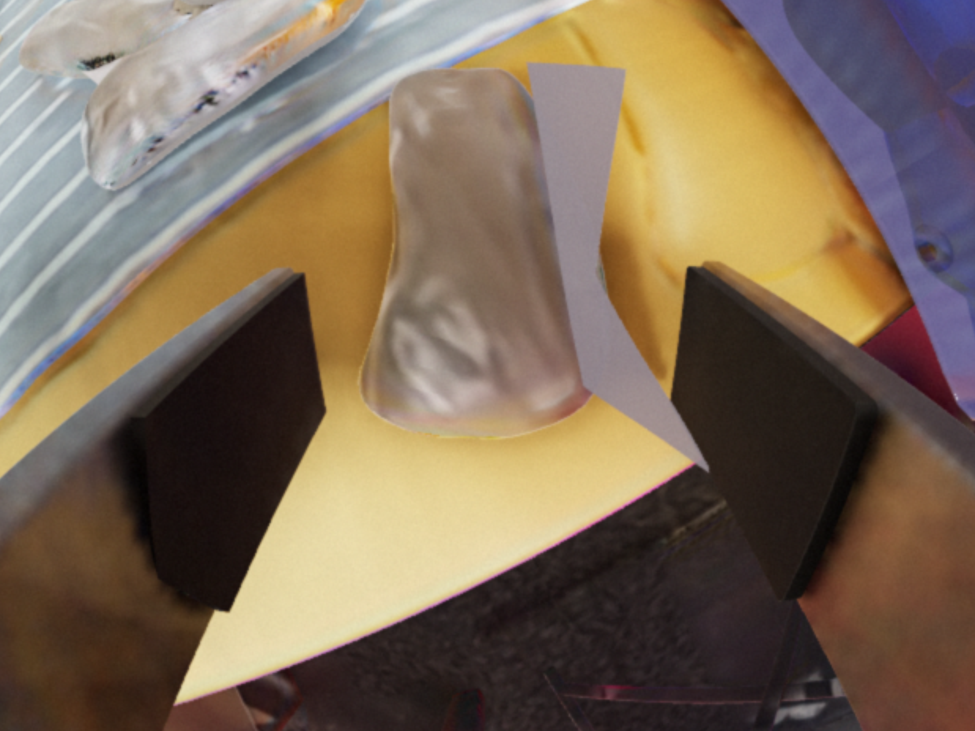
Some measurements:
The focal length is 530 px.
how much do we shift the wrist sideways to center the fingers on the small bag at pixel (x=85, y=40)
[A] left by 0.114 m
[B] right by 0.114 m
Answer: A
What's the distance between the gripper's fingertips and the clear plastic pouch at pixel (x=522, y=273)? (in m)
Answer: 0.017 m
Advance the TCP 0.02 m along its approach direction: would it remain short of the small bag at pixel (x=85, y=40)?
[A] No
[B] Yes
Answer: B
